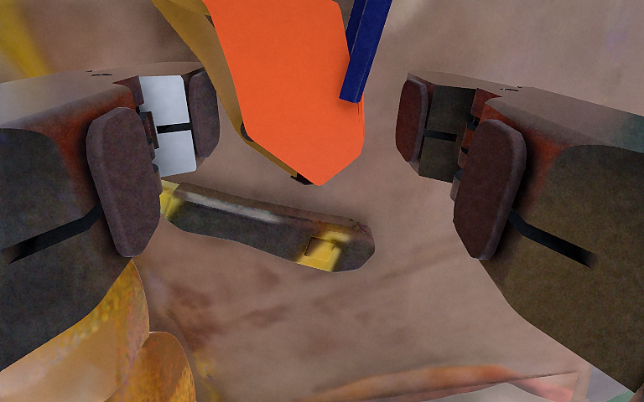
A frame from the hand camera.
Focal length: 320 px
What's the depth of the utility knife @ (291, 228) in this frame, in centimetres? Close to 18.9 cm.
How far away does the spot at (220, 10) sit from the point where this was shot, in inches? The camera is 4.1 in from the spot at (220, 10).
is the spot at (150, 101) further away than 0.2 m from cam No
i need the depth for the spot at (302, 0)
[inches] 4.0 in.
